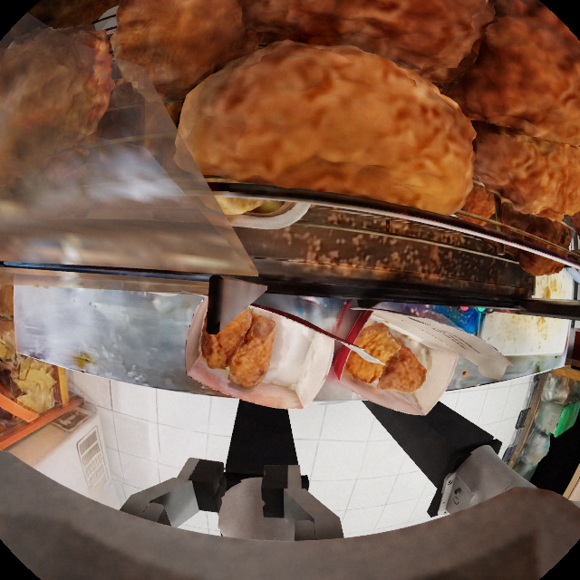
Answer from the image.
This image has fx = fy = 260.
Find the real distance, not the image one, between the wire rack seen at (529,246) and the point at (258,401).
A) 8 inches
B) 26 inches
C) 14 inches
C
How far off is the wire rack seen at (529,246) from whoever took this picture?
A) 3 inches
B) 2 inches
A
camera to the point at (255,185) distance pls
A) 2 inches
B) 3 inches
B
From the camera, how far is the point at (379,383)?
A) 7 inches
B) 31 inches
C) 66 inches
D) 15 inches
D
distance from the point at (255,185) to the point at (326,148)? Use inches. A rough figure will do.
1 inch
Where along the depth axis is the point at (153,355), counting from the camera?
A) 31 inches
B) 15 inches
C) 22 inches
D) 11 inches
B
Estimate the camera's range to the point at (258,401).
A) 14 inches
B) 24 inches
A
